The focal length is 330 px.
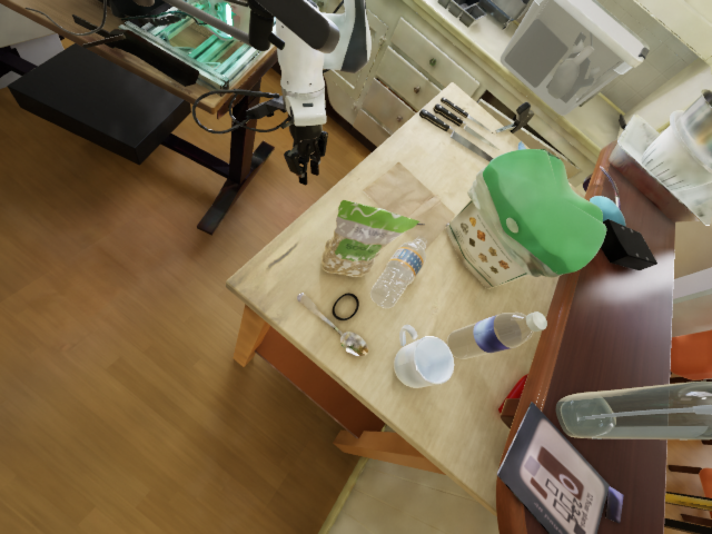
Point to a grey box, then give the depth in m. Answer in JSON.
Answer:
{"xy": [545, 38], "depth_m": 1.216}

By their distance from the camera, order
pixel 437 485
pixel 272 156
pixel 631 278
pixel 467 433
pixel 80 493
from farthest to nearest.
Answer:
pixel 272 156 > pixel 80 493 > pixel 437 485 > pixel 631 278 > pixel 467 433

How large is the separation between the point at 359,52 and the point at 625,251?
0.71m

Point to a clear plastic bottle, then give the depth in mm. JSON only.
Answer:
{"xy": [393, 277], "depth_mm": 652}

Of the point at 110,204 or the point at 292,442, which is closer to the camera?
the point at 292,442

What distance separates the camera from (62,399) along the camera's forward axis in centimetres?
112.0

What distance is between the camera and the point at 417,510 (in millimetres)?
876

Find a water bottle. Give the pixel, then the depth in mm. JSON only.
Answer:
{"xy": [494, 337], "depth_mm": 577}

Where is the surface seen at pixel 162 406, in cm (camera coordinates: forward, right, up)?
(121.1, -71.2, -51.5)

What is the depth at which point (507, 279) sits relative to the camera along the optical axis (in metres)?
0.74

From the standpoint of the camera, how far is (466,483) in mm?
594

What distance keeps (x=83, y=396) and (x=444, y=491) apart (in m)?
1.22

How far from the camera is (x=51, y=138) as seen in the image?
146.7 cm

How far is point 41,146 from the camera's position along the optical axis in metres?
1.44

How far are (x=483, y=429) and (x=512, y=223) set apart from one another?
16.14 inches

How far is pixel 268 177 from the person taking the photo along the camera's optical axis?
1.79 m

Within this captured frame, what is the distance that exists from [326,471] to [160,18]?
159.1 cm

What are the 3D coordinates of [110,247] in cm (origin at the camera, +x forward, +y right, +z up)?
(136.9, -102.3, 8.1)

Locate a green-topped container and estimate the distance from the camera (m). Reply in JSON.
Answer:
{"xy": [546, 227], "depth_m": 0.618}

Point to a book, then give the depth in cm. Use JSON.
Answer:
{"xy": [562, 482], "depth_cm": 47.9}

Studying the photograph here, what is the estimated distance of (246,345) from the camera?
3.407 feet

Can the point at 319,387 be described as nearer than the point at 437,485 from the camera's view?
No
